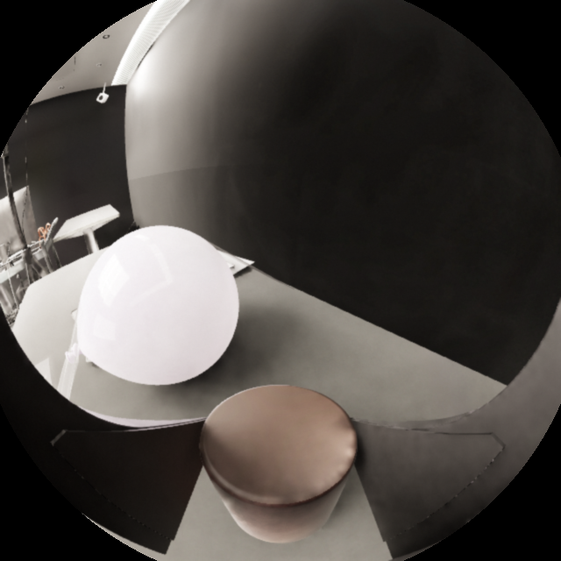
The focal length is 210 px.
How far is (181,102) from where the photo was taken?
2.843 ft

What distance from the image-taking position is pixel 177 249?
15.7 centimetres

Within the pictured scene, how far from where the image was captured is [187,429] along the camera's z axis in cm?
6.4

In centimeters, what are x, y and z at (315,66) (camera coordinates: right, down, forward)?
(10.8, -67.1, 40.9)

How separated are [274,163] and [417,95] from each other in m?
0.528

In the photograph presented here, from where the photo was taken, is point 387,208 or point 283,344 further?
point 387,208

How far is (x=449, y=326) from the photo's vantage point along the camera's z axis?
1.596 feet

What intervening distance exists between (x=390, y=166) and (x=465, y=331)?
0.527 m

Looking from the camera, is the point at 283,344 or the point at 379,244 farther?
the point at 379,244

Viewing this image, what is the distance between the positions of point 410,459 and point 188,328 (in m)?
0.153

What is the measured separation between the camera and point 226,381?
0.216m

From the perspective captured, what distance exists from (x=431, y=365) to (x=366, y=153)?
1.734ft

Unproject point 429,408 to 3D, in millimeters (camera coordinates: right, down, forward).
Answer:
(173, 150, 171)

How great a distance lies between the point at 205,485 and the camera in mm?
113

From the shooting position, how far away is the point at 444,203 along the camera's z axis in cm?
39.2

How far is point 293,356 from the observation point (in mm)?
253

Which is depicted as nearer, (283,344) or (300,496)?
(300,496)
